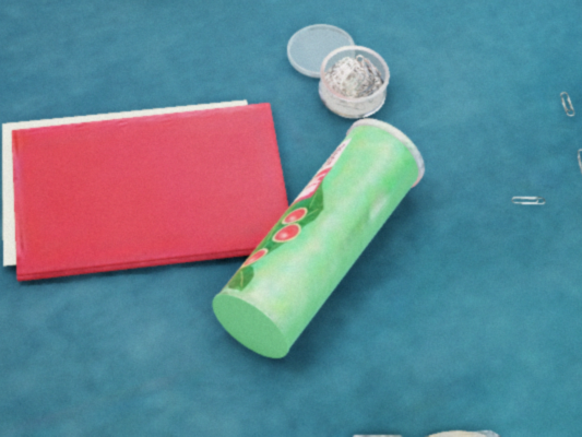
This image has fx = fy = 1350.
How far from the camera would you say point (532,43) is?

48.4 inches

How far is point (458,296) from where the picture was taken?

42.0 inches

Depth estimate for the green chips can at pixel (351,179), please.

41.4 inches

